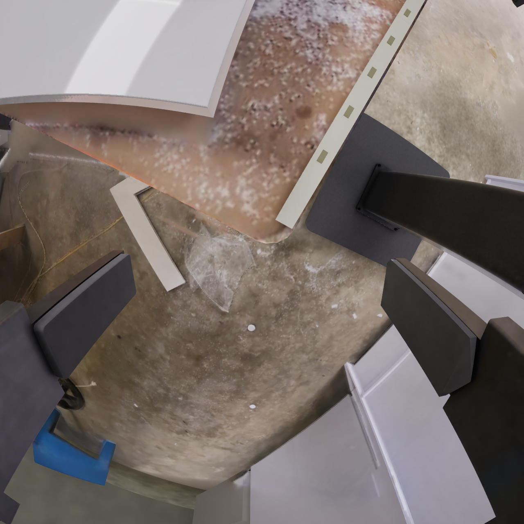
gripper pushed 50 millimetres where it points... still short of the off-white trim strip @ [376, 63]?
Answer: Yep.
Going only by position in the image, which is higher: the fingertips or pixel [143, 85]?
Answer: Pixel [143, 85].
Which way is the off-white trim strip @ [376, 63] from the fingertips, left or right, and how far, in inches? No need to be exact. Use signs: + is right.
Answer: 3
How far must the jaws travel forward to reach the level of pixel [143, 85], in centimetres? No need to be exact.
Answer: 3
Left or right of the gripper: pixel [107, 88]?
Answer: left
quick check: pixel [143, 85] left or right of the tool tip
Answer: left
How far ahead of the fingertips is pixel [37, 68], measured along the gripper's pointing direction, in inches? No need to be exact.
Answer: 1
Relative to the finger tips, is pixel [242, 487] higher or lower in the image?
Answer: Lower.
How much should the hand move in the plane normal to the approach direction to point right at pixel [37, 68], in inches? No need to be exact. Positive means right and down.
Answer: (-4, -4)
